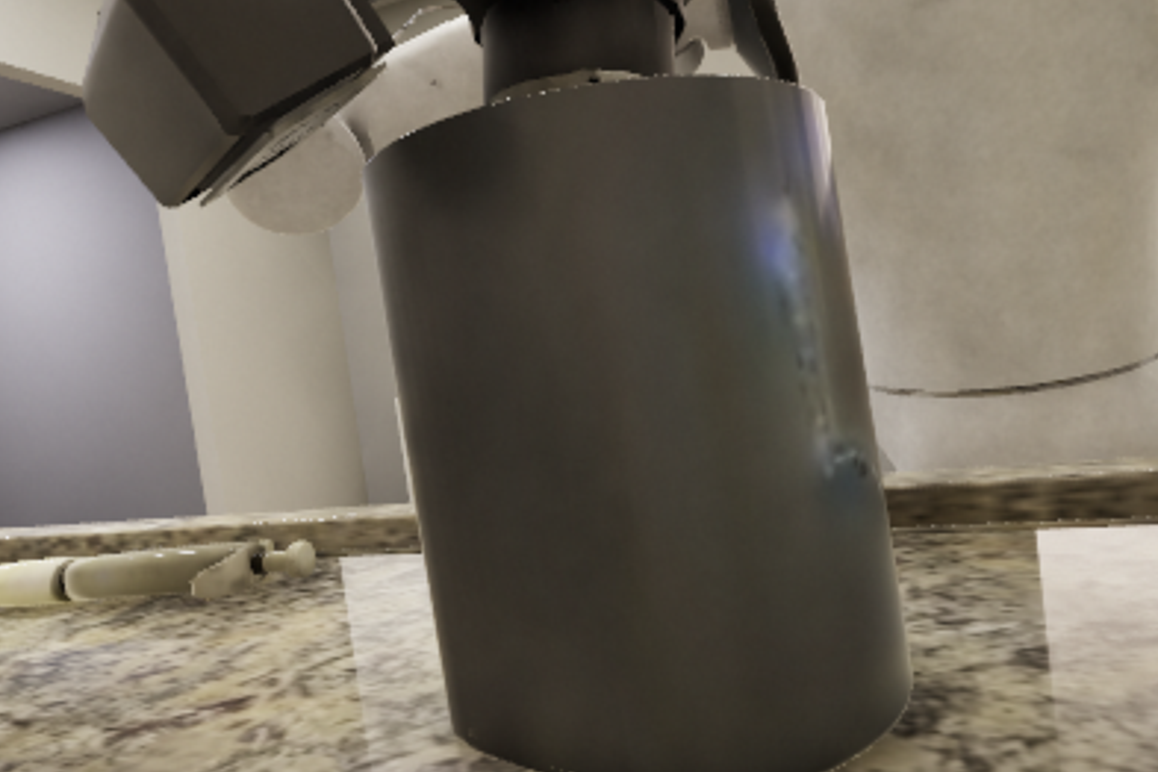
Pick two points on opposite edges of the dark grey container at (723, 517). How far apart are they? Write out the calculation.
Real size ≈ 12.0 cm
Edge pixels: (410, 481), (871, 409)
Apparent size = √((871 - 410)² + (481 - 409)²) = 467 px
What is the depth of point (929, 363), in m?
0.526
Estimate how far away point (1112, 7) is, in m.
0.432
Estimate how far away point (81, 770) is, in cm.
22.1
